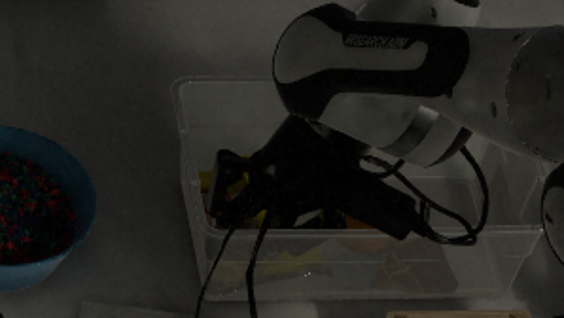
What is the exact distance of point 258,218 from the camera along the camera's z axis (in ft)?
12.859

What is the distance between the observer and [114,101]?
4.046 m

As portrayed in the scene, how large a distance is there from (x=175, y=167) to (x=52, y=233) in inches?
7.15

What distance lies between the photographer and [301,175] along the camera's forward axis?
368.6cm

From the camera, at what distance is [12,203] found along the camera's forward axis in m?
3.877

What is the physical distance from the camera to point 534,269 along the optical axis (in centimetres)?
397.8

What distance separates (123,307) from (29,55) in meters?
0.328

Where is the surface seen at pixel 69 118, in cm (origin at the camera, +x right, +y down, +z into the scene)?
(-19.9, -3.8, 402.0)

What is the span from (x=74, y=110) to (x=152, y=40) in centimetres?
12.8

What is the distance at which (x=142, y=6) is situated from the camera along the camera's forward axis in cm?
414.3

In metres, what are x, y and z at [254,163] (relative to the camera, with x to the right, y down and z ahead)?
(-0.024, 0.004, 3.804)

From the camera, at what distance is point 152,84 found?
407.0 centimetres

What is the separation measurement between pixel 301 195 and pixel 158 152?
0.233 meters

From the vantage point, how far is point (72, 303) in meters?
3.856
